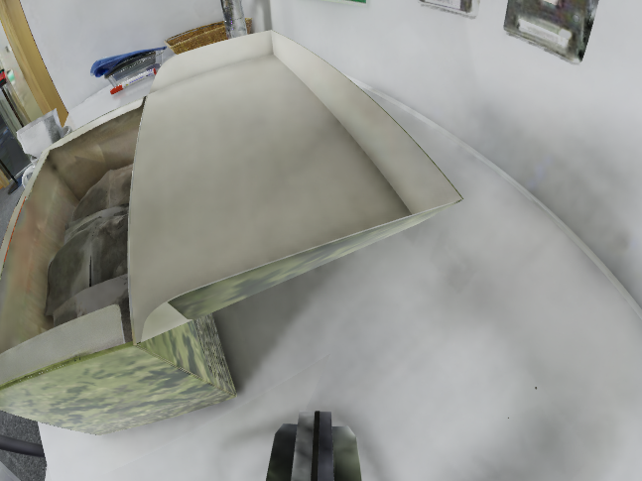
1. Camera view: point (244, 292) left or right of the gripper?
left
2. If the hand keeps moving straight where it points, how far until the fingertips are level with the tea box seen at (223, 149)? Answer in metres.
0.102
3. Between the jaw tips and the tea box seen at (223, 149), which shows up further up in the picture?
the tea box seen at (223, 149)
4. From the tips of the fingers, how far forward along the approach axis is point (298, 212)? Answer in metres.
0.066
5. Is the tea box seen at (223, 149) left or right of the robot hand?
left
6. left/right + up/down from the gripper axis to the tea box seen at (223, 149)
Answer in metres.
left 0.057, up 0.092
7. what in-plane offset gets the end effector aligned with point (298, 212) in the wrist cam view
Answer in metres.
left 0.010, up 0.059
